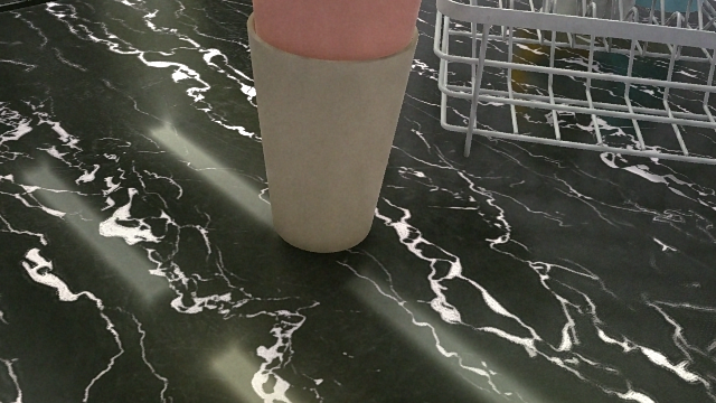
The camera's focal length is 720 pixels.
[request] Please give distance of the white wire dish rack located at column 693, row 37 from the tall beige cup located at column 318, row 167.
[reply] 24.4 cm
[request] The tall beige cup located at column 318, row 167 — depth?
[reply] 37.6 cm
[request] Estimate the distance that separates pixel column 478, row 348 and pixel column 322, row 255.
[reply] 10.6 cm
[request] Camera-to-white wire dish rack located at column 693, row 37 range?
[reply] 43.4 cm
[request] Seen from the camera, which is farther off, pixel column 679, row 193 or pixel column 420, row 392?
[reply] pixel column 679, row 193
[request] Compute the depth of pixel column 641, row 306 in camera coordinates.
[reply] 40.7 cm
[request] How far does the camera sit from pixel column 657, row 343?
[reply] 38.4 cm
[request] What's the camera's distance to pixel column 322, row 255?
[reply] 42.1 cm
